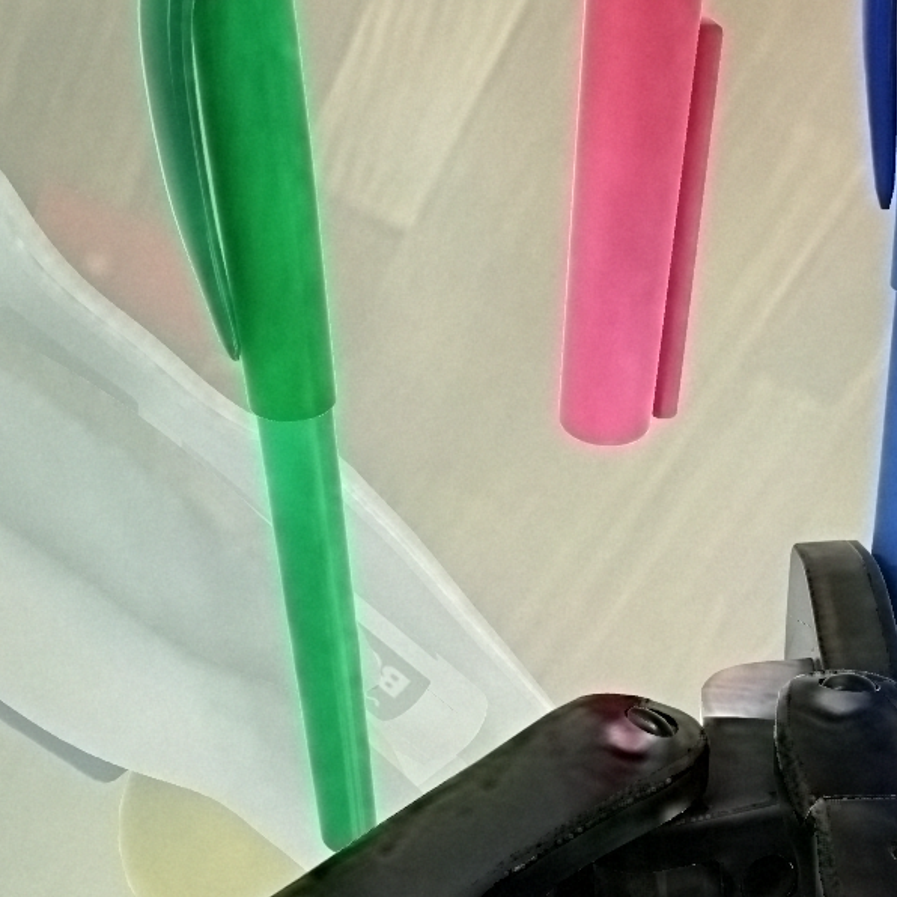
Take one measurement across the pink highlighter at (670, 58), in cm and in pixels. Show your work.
True size ≈ 1.5 cm
Edge pixels: (581, 53), (720, 62)
Size in the image = √((720 - 581)² + (62 - 53)²) = 139 px
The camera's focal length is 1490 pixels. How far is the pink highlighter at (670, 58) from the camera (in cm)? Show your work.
Distance = focal length · true size / size in the image = 1490 · 1.5 / 139 = 16.1 cm
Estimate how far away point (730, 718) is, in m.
0.14
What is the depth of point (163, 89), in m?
0.15
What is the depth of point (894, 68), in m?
0.14
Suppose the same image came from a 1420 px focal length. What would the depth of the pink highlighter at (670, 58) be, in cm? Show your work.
Distance = focal length · true size / size in the image = 1420 · 1.5 / 139 = 15.3 cm
